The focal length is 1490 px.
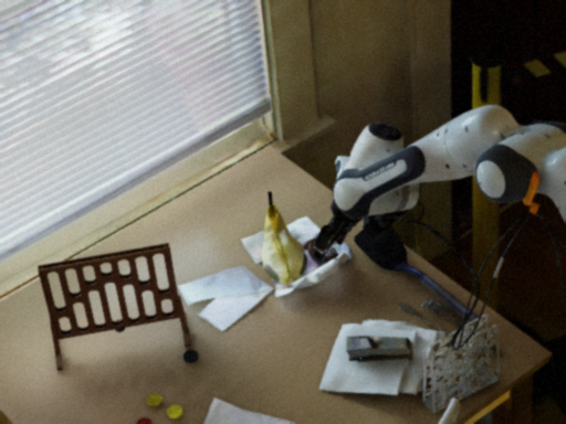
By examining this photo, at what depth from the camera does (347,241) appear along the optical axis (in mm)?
3254

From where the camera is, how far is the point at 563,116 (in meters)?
4.38

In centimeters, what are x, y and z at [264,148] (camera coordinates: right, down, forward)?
(-4.3, -15.0, 351.5)

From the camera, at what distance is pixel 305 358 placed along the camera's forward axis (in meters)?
3.01

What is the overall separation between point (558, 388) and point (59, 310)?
146.3 cm

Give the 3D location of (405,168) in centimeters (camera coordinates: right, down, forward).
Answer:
(22.7, -8.1, 277.0)

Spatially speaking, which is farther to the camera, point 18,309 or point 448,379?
point 18,309

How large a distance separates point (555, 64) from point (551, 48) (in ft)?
2.96

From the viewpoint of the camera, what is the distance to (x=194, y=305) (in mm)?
3147

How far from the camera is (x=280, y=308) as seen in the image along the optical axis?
10.231 feet

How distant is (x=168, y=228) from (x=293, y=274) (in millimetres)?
357

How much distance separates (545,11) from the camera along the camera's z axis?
13.318 ft

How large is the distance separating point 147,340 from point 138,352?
1.44 inches

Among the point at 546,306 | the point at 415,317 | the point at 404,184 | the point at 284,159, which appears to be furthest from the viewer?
the point at 546,306

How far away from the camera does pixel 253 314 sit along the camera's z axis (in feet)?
10.21

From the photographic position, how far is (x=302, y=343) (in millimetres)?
3038

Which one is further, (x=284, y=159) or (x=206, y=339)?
(x=284, y=159)

